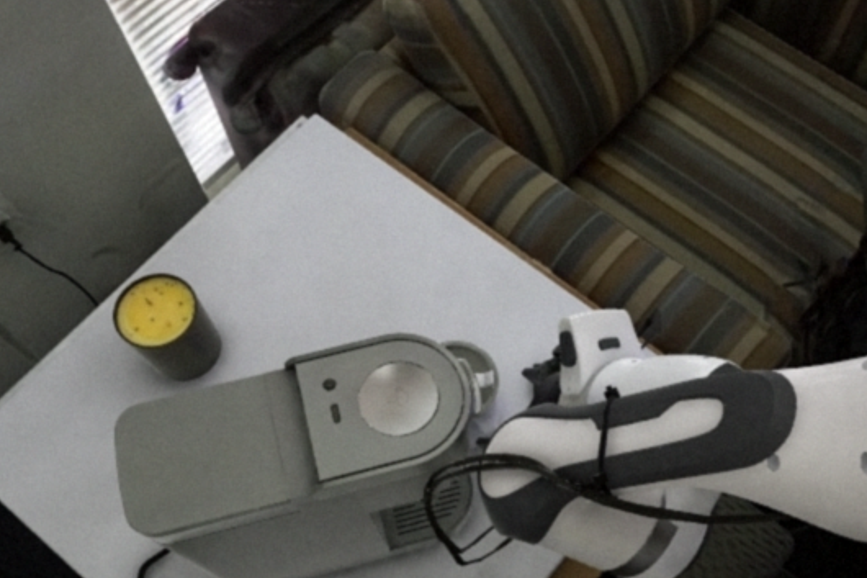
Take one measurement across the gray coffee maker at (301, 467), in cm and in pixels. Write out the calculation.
True span ≈ 27.0 cm
Edges: (124, 515), (469, 422)
Span in the image = sqrt((469 - 124)^2 + (515 - 422)^2) = 357 px
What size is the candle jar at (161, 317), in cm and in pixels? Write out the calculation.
True span ≈ 12.9 cm
Edges: (129, 284), (212, 368)
Span in the image = sqrt((212 - 129)^2 + (368 - 284)^2) = 118 px
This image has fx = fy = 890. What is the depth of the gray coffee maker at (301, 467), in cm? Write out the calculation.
Distance from the camera = focal length * true span / span in the image = 890 * 27.0 / 357 = 67.3 cm
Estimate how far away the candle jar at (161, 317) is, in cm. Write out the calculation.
Distance from the camera = focal length * true span / span in the image = 890 * 12.9 / 118 = 97.3 cm
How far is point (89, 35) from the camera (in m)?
1.286
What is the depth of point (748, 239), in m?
1.377
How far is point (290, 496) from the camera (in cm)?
67.9
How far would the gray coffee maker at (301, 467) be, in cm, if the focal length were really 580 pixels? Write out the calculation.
Distance from the camera = focal length * true span / span in the image = 580 * 27.0 / 357 = 43.9 cm
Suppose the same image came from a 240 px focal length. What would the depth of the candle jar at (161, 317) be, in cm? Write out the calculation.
Distance from the camera = focal length * true span / span in the image = 240 * 12.9 / 118 = 26.2 cm
